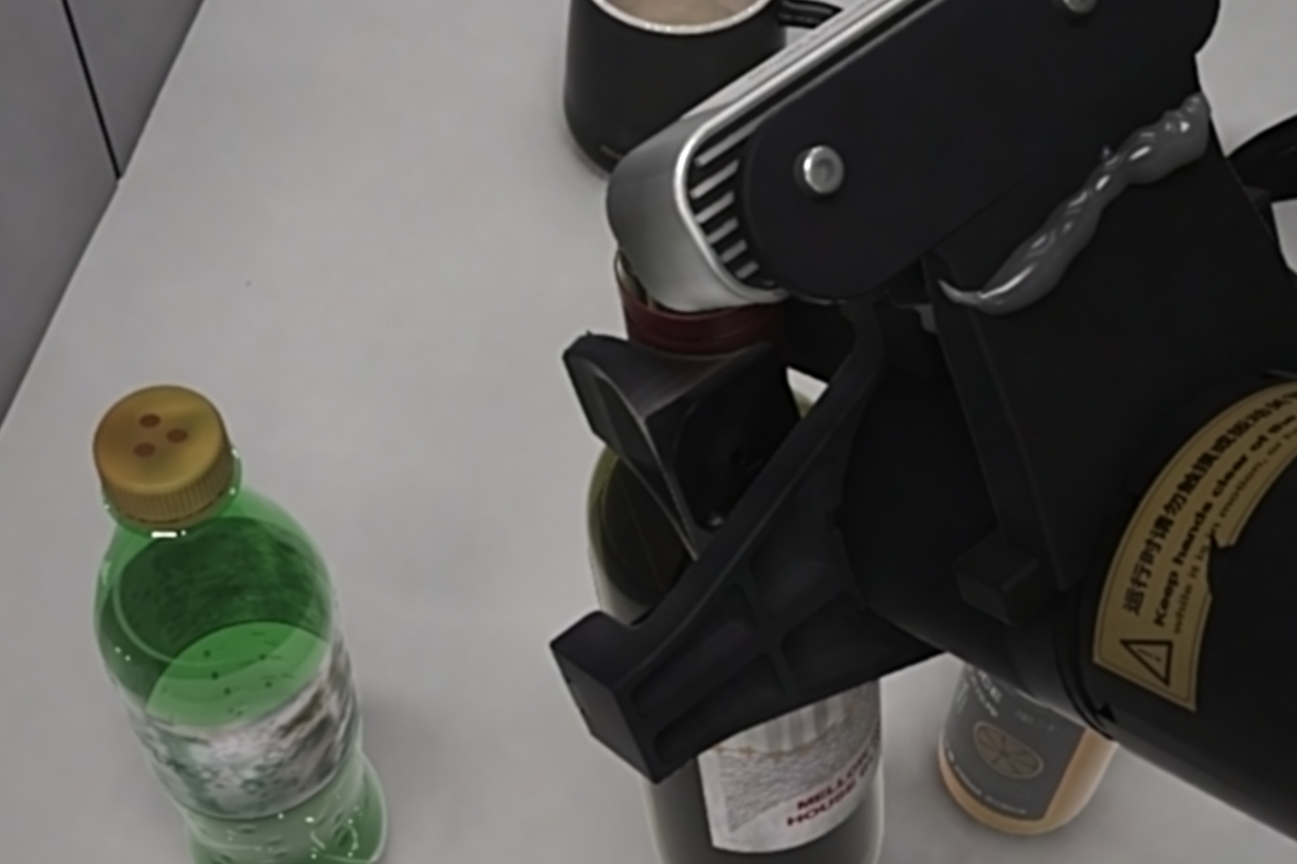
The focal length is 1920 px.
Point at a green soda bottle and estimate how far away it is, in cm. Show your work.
Position in the image: (266, 724)
Endpoints: (134, 731), (351, 658)
Size in pixels = sqrt((351 - 134)^2 + (731 - 658)^2) = 229 px
Real size: about 6.0 cm
Distance = focal length * real size / size in pixels = 1920 * 6.0 / 229 = 50.3 cm
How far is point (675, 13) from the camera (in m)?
0.831
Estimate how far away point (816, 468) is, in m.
0.287
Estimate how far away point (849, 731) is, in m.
0.430
